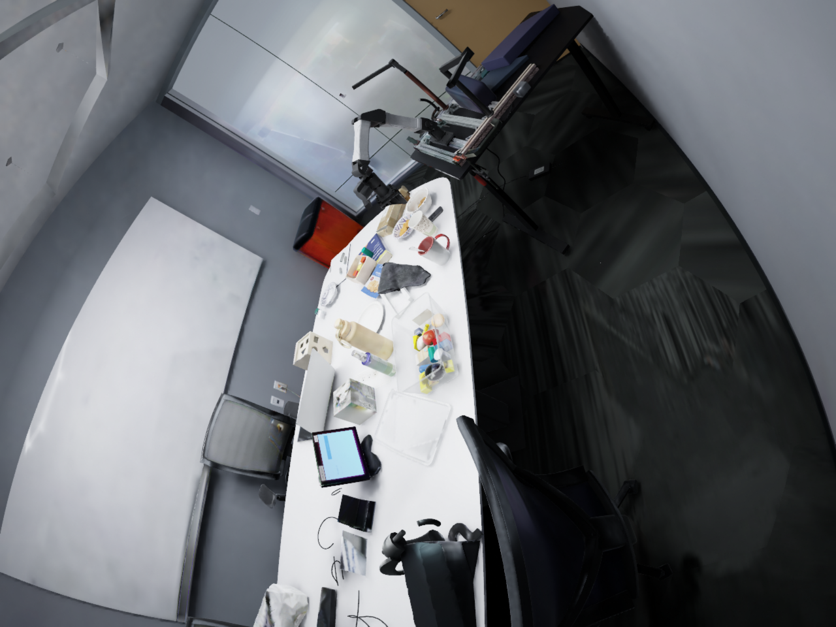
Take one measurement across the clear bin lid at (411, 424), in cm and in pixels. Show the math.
Actual span: about 21.4 cm
Opposite edges: (401, 455), (422, 396)
Span in pixels = sqrt((422 - 401)^2 + (455 - 396)^2) = 63 px
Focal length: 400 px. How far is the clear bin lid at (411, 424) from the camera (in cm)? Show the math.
Depth = focal length * actual span / span in pixels = 400 * 21.4 / 63 = 135.9 cm
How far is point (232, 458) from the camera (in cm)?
229.3
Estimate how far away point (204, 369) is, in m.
2.645
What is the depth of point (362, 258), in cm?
197.0
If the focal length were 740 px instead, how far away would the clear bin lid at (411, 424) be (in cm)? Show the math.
Depth = focal length * actual span / span in pixels = 740 * 21.4 / 63 = 251.4 cm
